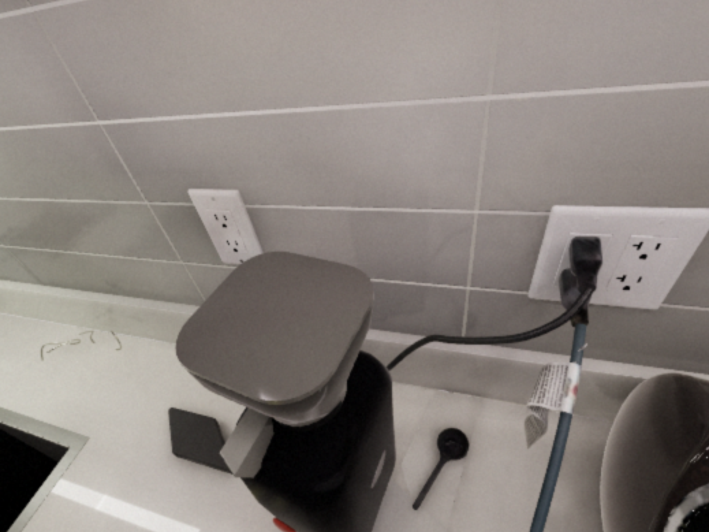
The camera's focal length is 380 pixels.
the spot at pixel (275, 52) z-depth ... 0.32 m
distance camera to the hopper lid at (287, 337) ... 0.23 m
the dark gray square slab at (202, 435) distance from viewpoint ... 0.53 m
the black coffee grinder at (335, 465) depth estimate ... 0.28 m
closest to lens, the spot at pixel (544, 458) or the spot at pixel (361, 458) ... the spot at pixel (361, 458)
camera range to the spot at pixel (706, 240) ... 0.33 m
the spot at pixel (103, 468) or the spot at pixel (305, 490) farther away ... the spot at pixel (103, 468)
